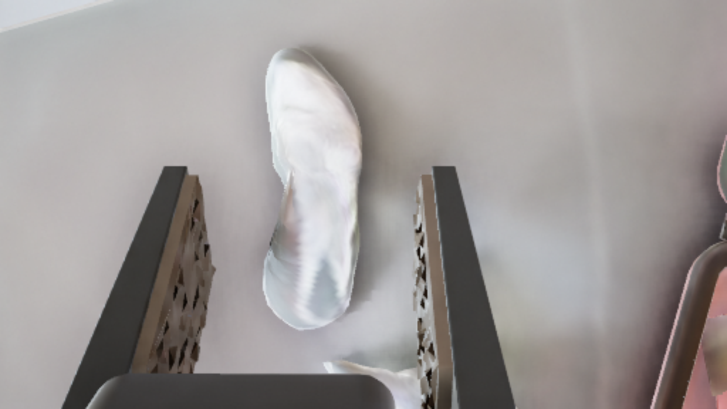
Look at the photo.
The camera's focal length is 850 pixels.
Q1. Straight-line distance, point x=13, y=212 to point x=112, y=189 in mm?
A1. The real-world distance between point x=13, y=212 and point x=112, y=189 is approximately 21 millimeters.

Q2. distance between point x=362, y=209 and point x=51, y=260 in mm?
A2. The distance of point x=362, y=209 from point x=51, y=260 is about 64 millimeters.

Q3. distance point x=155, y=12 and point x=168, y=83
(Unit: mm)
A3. Point x=168, y=83 lies at a distance from point x=155, y=12 of about 16 millimeters.

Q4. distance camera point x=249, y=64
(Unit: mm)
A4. From the viewpoint of this photo, point x=249, y=64 is 176 millimeters away.

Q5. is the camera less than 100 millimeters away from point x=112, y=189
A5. nope

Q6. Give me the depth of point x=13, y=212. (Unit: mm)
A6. Measured from the camera, point x=13, y=212 is 172 millimeters away.

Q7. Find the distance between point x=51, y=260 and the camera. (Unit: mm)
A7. Judging by eye, point x=51, y=260 is 171 millimeters from the camera.

